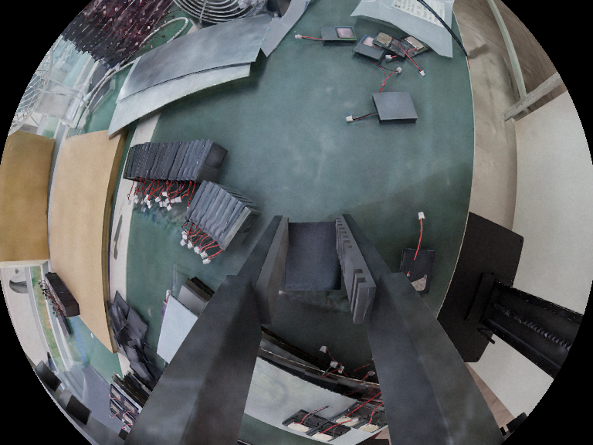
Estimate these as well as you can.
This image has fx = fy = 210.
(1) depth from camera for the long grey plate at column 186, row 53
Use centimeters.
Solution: about 14.5 cm
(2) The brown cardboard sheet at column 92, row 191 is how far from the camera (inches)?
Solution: about 6.9 in
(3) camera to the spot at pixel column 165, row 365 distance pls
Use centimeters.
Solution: about 16.7 cm
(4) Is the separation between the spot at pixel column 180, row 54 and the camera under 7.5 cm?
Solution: no
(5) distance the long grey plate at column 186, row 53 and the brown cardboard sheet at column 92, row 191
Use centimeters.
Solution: about 20.5 cm
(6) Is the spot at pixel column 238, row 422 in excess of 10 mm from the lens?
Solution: yes
